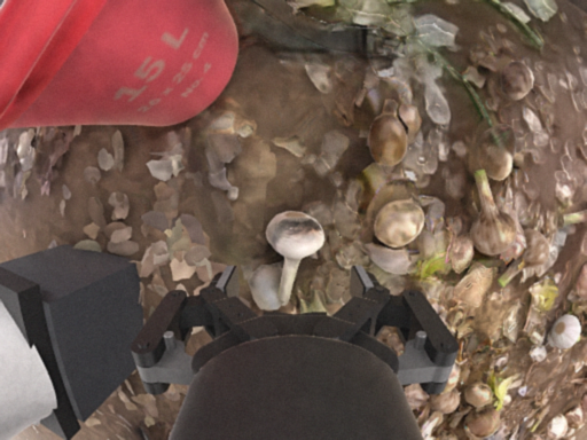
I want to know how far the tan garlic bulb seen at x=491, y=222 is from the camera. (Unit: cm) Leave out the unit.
24
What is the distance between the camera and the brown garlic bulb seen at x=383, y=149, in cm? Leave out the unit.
24
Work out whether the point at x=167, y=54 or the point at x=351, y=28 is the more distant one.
point at x=351, y=28
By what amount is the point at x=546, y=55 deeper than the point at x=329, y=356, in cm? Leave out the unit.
17
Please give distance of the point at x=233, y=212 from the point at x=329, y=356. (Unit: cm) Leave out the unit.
24
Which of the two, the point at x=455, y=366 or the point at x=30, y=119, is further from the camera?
point at x=455, y=366
